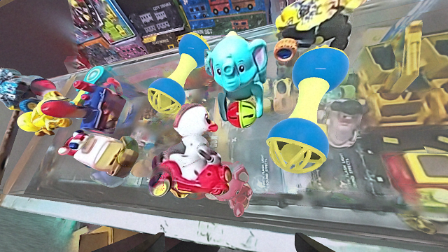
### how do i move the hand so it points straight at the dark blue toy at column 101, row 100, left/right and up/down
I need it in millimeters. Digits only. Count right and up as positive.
(-245, 115)

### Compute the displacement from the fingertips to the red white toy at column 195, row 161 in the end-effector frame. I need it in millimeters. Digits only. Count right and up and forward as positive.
(-40, 24, 86)

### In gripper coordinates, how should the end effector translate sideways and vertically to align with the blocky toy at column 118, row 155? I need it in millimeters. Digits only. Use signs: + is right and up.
(-171, 20)

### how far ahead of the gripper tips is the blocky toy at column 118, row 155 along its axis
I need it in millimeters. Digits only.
127

